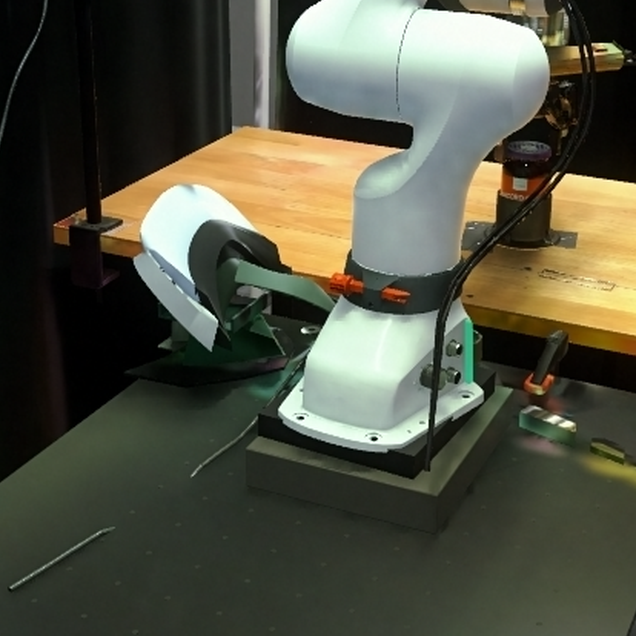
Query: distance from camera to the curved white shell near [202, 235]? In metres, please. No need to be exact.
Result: 1.4m
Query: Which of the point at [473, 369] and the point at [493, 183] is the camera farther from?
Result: the point at [493, 183]
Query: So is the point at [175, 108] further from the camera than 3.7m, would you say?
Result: no
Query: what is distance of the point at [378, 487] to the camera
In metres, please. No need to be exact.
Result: 1.2m
